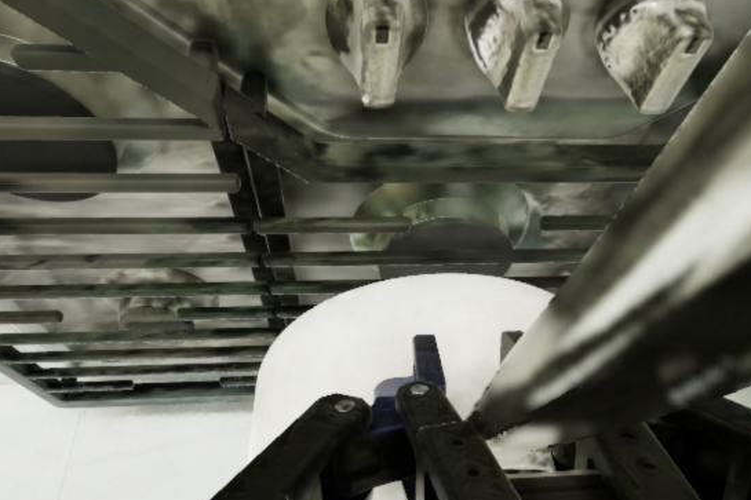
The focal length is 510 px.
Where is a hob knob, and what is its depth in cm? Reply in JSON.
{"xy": [367, 19], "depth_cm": 18.7}
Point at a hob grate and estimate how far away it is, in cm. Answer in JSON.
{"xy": [375, 160], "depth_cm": 25.9}
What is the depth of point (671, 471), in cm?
8.8
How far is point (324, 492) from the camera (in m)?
0.124
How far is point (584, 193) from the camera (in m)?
0.379
